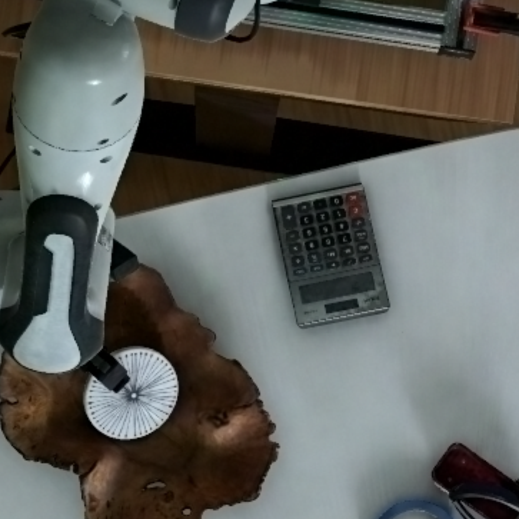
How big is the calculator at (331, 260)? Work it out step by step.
Actual size ≈ 14.6 cm
Edge pixels: (317, 191), (344, 320)
Size in the image = √((344 - 317)² + (320 - 191)²) = 132 px
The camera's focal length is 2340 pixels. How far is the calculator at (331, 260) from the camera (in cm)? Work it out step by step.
Depth = focal length · actual size / size in the image = 2340 · 14.6 / 132 = 258.8 cm
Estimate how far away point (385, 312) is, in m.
2.500
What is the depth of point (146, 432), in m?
2.483
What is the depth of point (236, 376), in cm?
247.1
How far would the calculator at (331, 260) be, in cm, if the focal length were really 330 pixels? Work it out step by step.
Depth = focal length · actual size / size in the image = 330 · 14.6 / 132 = 36.5 cm
